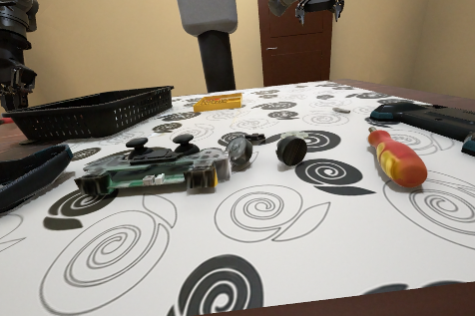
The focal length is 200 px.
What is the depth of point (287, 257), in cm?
10.4
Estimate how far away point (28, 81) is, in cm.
50.6
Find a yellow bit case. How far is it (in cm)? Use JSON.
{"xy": [202, 107], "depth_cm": 44.7}
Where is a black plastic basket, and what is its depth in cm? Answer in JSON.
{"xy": [49, 126], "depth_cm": 33.1}
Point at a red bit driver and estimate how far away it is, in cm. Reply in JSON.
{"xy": [389, 156], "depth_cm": 15.2}
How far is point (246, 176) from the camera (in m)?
0.180
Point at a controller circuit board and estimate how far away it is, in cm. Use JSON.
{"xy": [210, 166], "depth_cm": 16.3}
